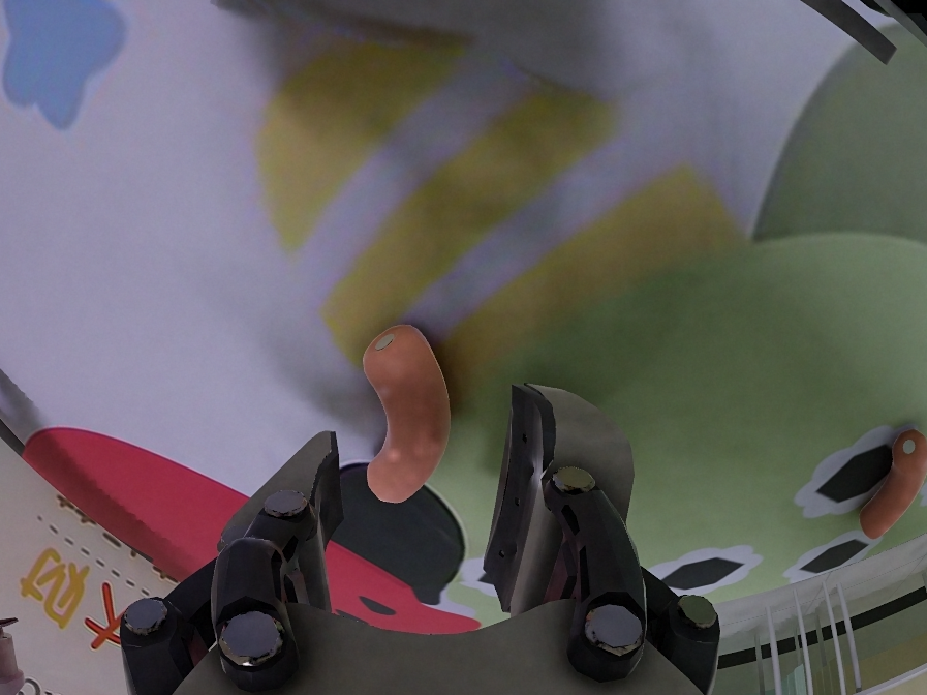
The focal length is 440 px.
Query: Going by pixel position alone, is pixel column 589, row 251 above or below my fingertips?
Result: above
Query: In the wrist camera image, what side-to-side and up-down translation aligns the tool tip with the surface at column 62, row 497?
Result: 13.1 inches left; 6.2 inches down
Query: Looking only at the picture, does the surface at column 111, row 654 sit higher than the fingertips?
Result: no
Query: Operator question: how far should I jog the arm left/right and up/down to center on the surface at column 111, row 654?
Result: 11.7 inches left; 11.9 inches down
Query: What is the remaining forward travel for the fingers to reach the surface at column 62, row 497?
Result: around 6.0 inches
